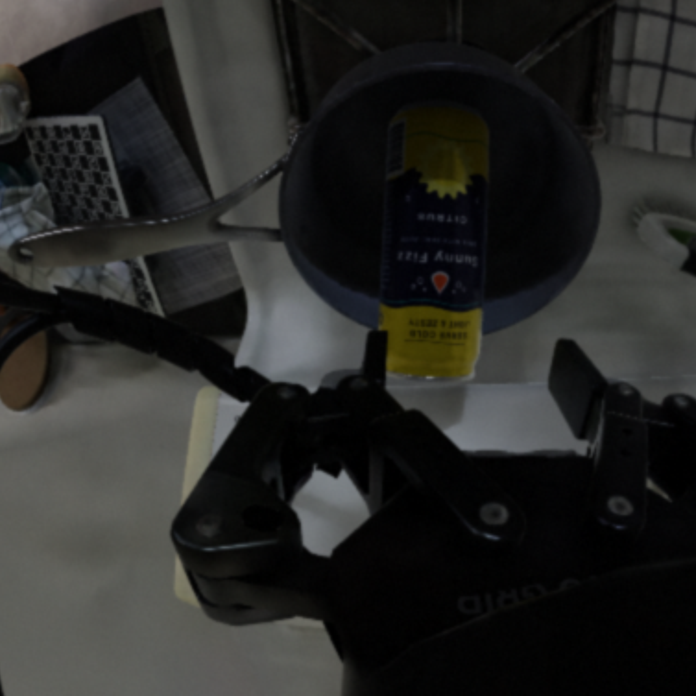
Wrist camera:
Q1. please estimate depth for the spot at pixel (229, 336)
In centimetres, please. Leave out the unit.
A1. 72

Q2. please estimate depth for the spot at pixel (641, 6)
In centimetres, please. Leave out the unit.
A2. 19

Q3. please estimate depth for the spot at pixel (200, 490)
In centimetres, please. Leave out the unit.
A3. 8

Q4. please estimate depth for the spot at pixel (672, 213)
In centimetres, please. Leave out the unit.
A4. 29

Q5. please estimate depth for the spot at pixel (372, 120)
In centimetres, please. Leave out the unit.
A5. 25

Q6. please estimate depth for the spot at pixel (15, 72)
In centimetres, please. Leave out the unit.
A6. 38

